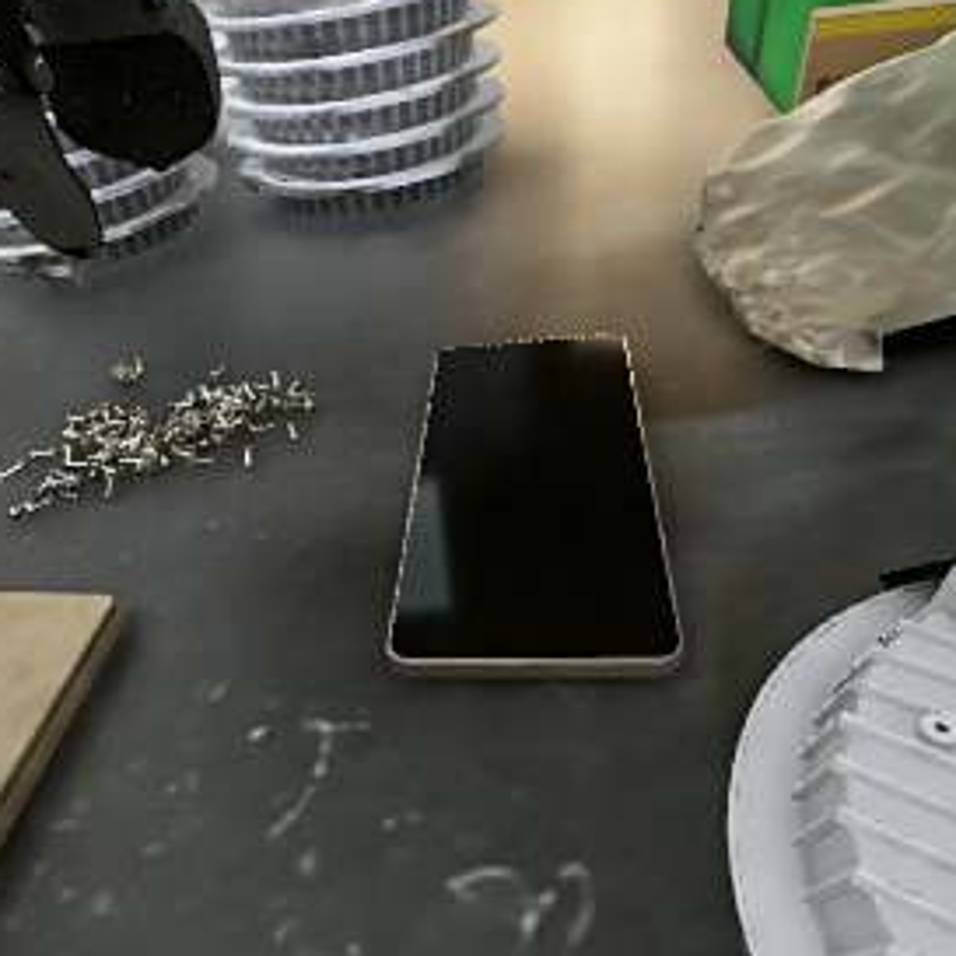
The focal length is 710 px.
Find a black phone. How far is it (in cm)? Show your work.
Location: (520, 537)
Edge pixels: (410, 506), (657, 506)
Apparent size = 657 - 410 = 247 px
Physical size ≈ 7.9 cm
Distance = focal length × physical size / apparent size = 710 × 7.9 / 247 = 22.7 cm
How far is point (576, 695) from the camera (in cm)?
19.0
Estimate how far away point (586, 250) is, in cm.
38.0
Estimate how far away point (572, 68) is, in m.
0.651
